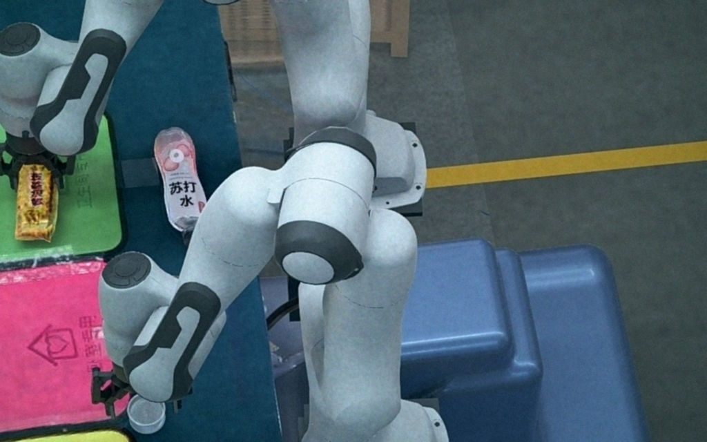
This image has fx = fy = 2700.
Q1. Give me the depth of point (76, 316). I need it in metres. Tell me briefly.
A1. Depth: 4.14 meters.

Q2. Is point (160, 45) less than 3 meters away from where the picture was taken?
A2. no

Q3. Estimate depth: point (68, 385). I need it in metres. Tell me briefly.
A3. Close to 4.08 meters.

